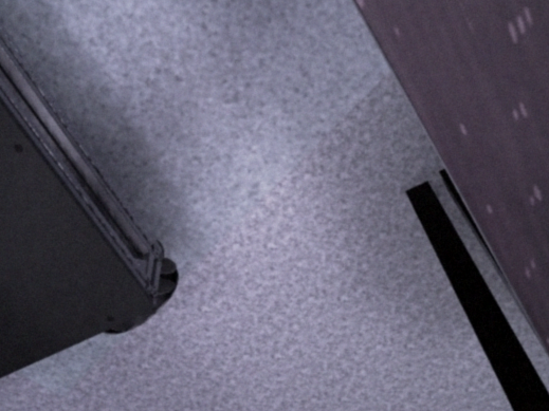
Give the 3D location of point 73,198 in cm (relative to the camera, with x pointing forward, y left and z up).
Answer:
(78.6, 23.8, 0.9)

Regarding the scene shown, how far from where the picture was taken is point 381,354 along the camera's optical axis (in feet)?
4.27

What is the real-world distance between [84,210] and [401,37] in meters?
0.49

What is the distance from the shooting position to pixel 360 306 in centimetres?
123.9

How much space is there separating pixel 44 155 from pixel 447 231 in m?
0.57

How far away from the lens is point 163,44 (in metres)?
0.96

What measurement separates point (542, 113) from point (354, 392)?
97.7cm

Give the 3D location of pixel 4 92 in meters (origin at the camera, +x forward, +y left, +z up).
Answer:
(0.740, 0.304, 0.127)

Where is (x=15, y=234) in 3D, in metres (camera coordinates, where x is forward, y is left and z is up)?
(0.802, 0.313, -0.035)

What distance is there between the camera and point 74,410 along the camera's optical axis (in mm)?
1324

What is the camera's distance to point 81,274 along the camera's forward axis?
83.8 centimetres

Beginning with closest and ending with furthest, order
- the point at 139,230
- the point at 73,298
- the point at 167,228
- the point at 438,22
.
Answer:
the point at 438,22, the point at 73,298, the point at 139,230, the point at 167,228

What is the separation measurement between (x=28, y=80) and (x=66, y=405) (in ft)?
2.47

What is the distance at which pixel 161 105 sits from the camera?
101.1 cm

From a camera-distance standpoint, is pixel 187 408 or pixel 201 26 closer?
pixel 201 26

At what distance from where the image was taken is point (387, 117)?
1049mm

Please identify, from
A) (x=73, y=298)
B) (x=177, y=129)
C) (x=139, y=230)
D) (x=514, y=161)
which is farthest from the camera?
(x=177, y=129)

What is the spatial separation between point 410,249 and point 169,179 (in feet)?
1.43

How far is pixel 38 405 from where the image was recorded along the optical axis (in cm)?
131.1

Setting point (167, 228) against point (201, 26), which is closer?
point (201, 26)

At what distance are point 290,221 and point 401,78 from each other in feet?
2.28

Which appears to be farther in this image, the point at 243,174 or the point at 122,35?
the point at 243,174

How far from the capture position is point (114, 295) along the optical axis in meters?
0.86
